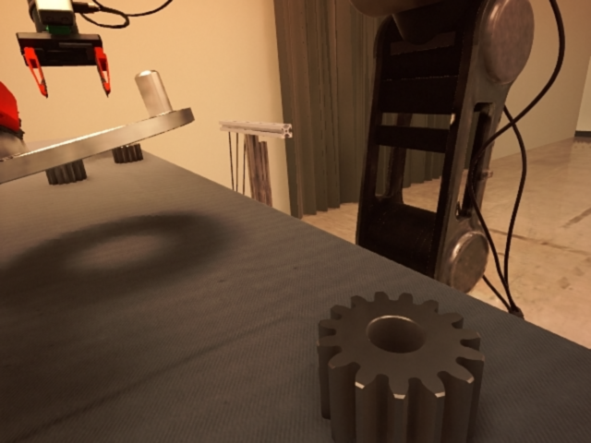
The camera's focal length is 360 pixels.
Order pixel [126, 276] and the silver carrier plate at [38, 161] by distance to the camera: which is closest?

silver carrier plate at [38, 161]

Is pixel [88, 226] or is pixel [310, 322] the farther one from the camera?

pixel [88, 226]

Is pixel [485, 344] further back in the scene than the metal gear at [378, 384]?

yes

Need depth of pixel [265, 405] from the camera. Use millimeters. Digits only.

107

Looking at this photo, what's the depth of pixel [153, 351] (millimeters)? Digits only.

134

